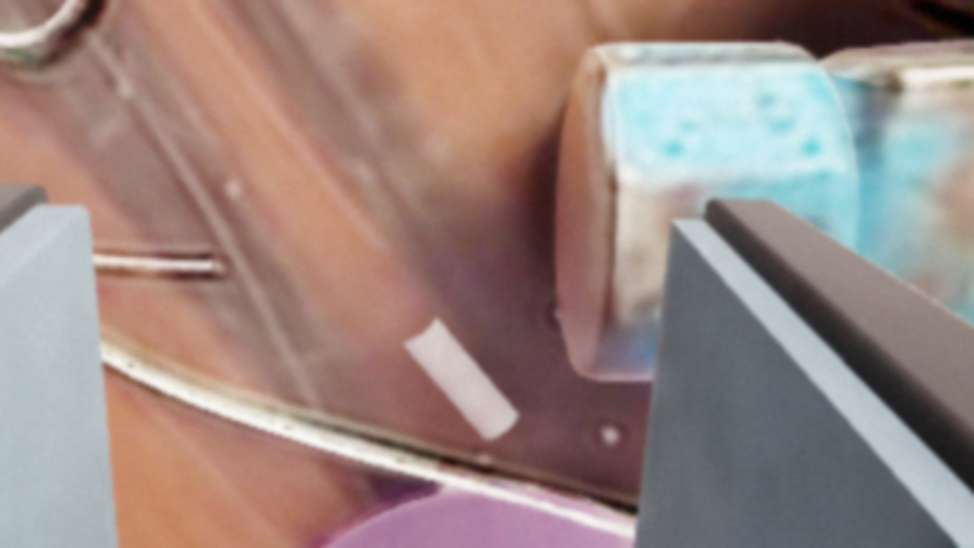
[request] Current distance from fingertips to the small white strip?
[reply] 0.086 meters
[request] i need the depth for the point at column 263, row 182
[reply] 0.152 meters
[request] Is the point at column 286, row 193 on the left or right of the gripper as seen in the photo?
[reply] left
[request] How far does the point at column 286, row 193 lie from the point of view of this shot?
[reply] 0.153 meters
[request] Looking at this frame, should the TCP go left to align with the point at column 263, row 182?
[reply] yep
